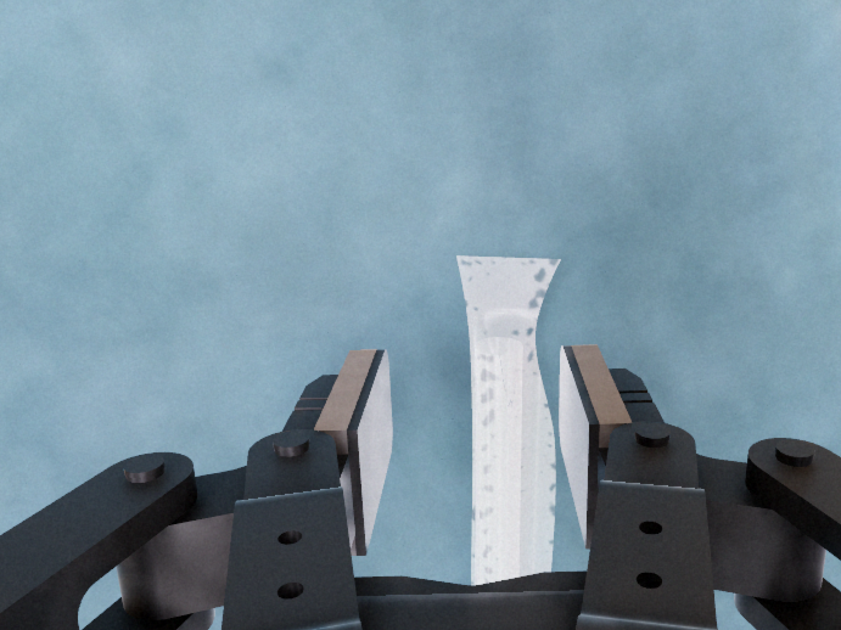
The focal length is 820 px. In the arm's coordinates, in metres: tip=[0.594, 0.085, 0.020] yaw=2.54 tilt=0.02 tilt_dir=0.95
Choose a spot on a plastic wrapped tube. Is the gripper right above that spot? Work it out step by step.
Plastic wrapped tube: pixel (503, 415)
Where the gripper would land: (475, 336)
Error right in the image: about 0.006 m
Error up in the image: about -0.018 m
Image right, in the arm's axes = (cos(yaw), sin(yaw)) = (cos(2.54), sin(2.54)) = (-0.824, 0.566)
Image up, in the arm's axes = (-sin(yaw), cos(yaw)) = (-0.566, -0.824)
Move = error right * image right + error up * image up = 0.006 * (-0.824, 0.566) + (-0.018) * (-0.566, -0.824) = (0.005, 0.018) m
New position = tip + move = (0.594, 0.085) + (0.005, 0.018) = (0.599, 0.103) m
Length of the move = sqrt(0.005^2 + 0.018^2) = 0.019 m
Lined up (within 0.02 m)? 0.019 < 0.02, so yes
